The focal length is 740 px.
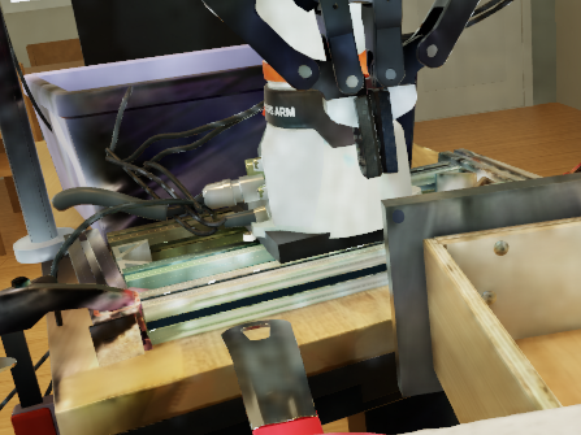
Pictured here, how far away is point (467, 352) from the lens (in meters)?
0.424

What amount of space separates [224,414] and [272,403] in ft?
1.538

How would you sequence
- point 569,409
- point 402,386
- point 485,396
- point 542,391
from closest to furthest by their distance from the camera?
1. point 569,409
2. point 542,391
3. point 485,396
4. point 402,386

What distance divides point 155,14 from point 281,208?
73.9 centimetres

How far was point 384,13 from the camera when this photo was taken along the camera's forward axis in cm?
30.1

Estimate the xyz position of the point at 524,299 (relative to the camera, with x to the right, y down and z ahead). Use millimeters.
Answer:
(169, 59, 521)

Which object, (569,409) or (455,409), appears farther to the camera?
(455,409)

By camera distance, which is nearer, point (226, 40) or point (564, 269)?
point (564, 269)

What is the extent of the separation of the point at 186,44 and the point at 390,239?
3.128 ft

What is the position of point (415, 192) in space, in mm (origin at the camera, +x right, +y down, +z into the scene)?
(130, -26, 766)

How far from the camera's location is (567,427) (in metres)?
0.185

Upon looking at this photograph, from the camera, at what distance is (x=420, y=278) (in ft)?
1.722

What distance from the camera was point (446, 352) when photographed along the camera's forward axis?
488 mm

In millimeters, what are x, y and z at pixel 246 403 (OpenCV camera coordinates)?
(-10, 41, 162)

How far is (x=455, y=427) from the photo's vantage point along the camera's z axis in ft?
0.631

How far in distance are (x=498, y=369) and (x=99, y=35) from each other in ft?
3.663

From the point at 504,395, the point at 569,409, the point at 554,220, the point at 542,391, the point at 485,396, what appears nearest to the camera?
the point at 569,409

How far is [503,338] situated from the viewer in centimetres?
36.5

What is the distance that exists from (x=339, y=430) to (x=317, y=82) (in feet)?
5.106

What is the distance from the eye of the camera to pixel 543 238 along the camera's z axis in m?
0.508

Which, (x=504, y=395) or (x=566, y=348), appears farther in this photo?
(x=566, y=348)

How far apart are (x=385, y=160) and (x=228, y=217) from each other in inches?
17.32

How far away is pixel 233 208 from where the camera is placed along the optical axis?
2.835 ft
